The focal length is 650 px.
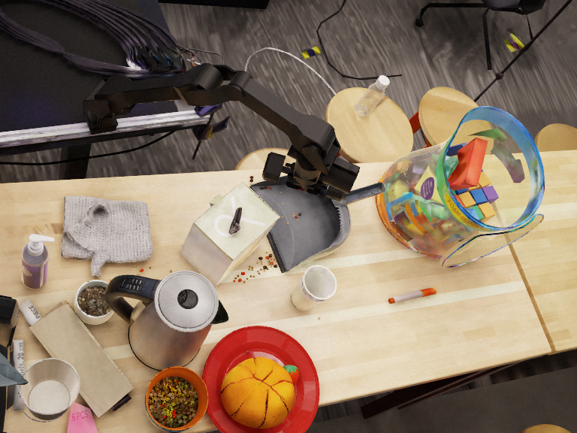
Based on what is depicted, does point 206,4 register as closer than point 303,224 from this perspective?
No

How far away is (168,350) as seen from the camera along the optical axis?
123.0 cm

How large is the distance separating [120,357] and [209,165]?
1.508 metres

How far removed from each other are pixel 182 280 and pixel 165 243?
0.282 metres

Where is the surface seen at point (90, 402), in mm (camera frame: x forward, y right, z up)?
(1226, -374, -351)

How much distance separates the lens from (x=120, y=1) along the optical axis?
5.782 ft

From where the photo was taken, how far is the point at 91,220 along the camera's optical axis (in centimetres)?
138.2

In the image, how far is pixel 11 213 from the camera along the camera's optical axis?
4.495ft

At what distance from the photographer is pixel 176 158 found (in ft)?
8.846

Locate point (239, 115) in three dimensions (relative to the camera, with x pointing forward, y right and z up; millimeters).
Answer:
(2897, -219, 451)

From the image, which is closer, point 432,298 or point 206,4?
point 432,298

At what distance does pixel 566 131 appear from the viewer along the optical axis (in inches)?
102.08

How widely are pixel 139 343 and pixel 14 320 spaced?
0.234 metres

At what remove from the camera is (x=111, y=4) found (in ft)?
5.678

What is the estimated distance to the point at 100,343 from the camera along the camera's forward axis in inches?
51.68

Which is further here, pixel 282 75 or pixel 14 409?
pixel 282 75

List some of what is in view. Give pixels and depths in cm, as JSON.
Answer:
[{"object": "grey cloth", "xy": [119, 226], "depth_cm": 140.3}, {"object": "small white bowl", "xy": [85, 316], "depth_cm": 127.7}, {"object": "white cardboard box", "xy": [214, 252], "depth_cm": 135.1}, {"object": "silver electric kettle", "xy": [187, 319], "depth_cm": 116.5}, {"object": "orange toy pumpkin", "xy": [242, 393], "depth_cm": 127.1}]

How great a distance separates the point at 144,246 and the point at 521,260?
103.6 centimetres
